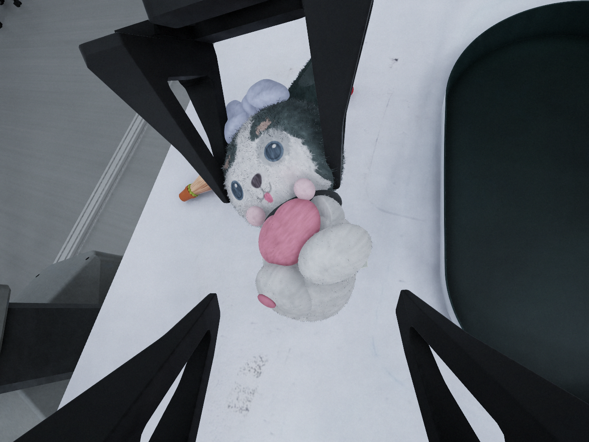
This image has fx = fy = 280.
How far is the spot at (x=331, y=172) laterally from where the fingertips are?
Right: 1 centimetre

Wrist camera view: which way, up or down, to aim the gripper at the spot at (x=191, y=70)?
Up

Forward gap along the approach axis between gripper tips and the spot at (x=475, y=251)?
9 centimetres

